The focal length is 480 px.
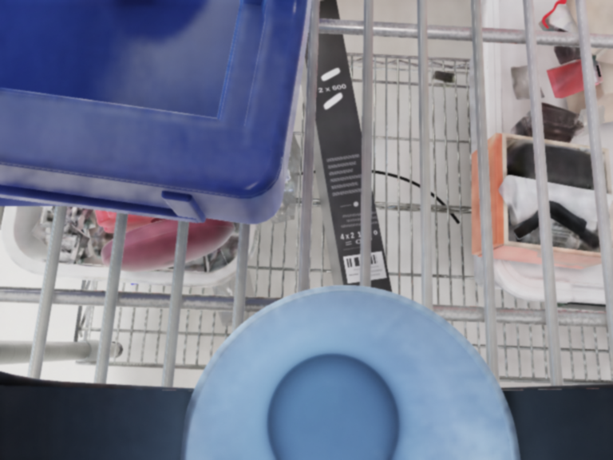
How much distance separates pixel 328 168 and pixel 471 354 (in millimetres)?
599

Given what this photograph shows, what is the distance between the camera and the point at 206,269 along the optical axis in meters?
0.634

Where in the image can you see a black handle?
(562, 212)

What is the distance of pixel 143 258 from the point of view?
0.518 meters

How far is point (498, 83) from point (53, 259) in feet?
2.042

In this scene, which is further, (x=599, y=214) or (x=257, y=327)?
(x=599, y=214)

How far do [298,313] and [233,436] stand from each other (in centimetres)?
3.2

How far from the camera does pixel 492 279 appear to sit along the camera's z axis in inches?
6.12

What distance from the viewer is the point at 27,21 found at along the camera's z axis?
0.548 feet

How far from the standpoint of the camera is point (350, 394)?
0.132 m

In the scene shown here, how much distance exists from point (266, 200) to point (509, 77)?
666 mm

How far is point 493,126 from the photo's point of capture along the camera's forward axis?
620 millimetres

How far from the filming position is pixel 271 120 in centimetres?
7.9

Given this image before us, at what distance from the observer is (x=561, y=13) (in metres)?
0.580

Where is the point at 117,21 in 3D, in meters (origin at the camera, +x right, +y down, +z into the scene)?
(-0.066, -0.072, 0.168)

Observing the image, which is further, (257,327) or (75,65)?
(75,65)

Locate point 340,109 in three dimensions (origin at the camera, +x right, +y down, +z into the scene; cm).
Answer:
(4.8, -17.0, 68.5)

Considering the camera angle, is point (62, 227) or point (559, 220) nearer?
point (62, 227)
